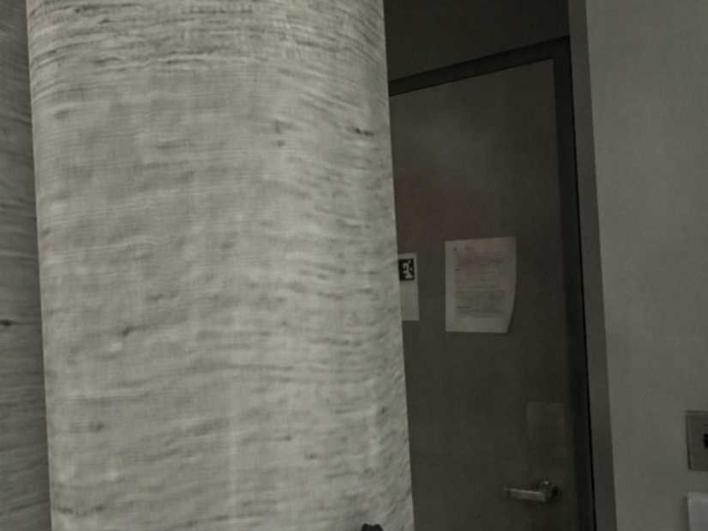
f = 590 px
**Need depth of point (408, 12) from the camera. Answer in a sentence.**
The distance between the lens and point (408, 12) is 1.87 m.

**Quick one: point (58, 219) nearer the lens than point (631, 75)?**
Yes

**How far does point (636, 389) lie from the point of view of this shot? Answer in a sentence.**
As far as I can tell, point (636, 389) is 1.18 m from the camera.

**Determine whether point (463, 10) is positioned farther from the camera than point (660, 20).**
Yes

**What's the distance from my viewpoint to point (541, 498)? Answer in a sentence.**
Looking through the camera, point (541, 498) is about 1.57 m away.

